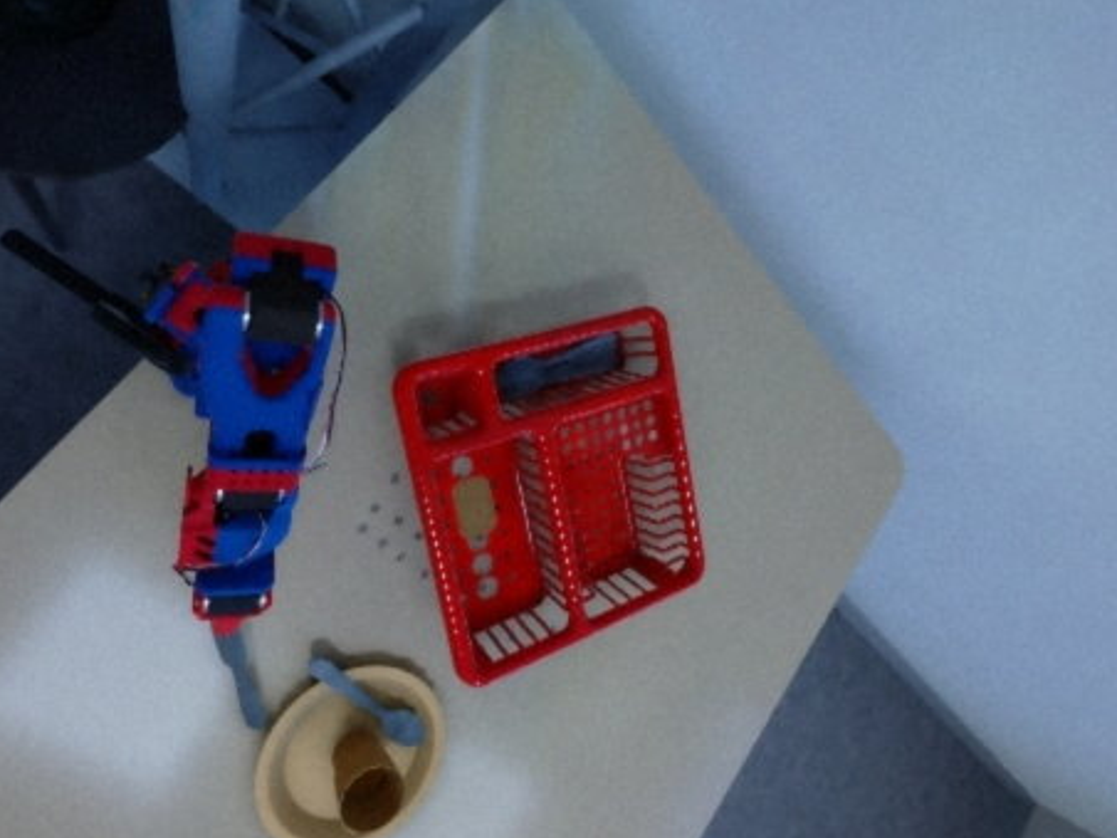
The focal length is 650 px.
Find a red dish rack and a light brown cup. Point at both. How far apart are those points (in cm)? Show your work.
Red dish rack: pixel (458, 394), depth ≈ 60.2 cm
Light brown cup: pixel (376, 784), depth ≈ 56.7 cm
Difference across the image ≈ 34.3 cm
Depth difference = 60.2 - 56.7 = 3.5 cm
Distance = √(difference across the image² + depth difference²) = √(34.3² + 3.5²) = 34.5 cm
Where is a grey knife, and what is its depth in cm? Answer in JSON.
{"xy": [231, 643], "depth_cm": 50.6}
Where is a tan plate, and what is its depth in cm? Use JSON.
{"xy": [297, 802], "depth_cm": 56.6}
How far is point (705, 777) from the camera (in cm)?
77.7
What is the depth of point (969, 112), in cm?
55.5
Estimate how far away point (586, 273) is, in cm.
67.1
